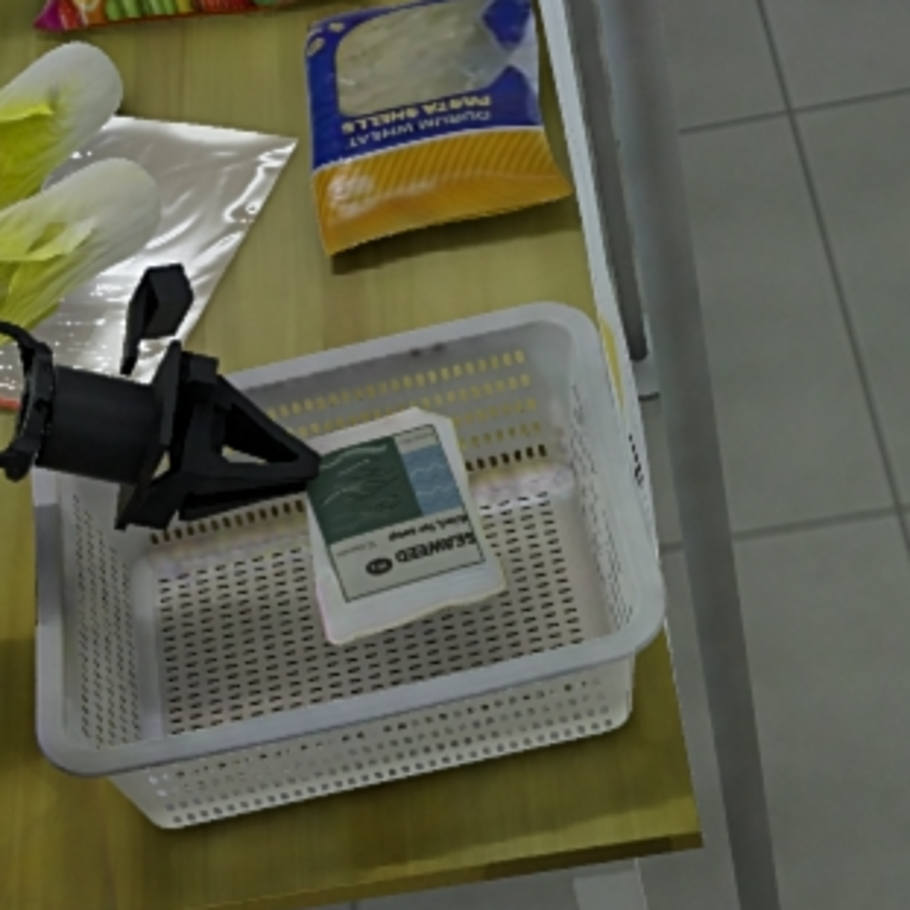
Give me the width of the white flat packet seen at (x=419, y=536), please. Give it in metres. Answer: 0.1
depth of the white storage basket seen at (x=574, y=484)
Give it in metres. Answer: 1.4
